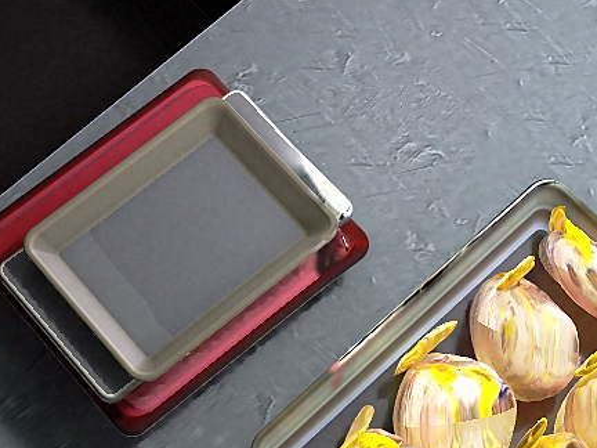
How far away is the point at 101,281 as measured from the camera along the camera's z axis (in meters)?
1.79

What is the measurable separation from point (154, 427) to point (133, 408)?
0.08 metres

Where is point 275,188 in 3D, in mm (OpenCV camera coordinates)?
(-24, -38, 1831)

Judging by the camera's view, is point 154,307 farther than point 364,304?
No

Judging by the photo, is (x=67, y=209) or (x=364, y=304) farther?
(x=364, y=304)

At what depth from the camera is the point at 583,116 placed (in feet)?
6.61

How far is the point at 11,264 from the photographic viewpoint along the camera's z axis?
70.77 inches

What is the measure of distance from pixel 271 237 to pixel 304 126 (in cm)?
22.1

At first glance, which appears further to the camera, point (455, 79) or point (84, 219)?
point (455, 79)

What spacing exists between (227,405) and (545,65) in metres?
0.56

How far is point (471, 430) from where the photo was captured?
1.76m

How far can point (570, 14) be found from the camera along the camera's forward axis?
81.32 inches

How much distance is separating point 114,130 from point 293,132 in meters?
0.22

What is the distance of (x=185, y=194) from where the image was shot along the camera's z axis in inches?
72.19

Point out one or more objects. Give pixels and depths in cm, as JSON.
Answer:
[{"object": "shallow rectangular pan", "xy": [187, 192], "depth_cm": 183.4}]

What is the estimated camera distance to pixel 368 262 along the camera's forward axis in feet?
6.35

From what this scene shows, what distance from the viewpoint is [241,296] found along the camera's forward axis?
1.78 metres

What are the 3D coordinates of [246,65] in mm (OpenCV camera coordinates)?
(-61, -187, 2023)
